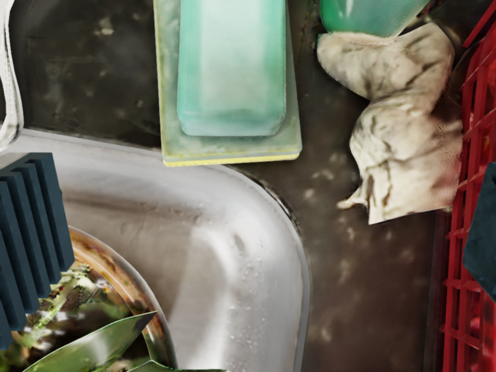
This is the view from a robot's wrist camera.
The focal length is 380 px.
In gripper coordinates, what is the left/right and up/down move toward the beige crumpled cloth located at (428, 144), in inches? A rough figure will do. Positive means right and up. [4, -1]
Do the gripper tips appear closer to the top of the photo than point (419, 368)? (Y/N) Y
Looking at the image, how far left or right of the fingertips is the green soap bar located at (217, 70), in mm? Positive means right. -21
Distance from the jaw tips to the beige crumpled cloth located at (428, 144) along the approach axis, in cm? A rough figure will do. 14
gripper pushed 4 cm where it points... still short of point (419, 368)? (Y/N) Y
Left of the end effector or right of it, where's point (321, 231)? right
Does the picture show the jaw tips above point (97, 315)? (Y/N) Y
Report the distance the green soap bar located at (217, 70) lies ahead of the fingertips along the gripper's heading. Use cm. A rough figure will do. 13
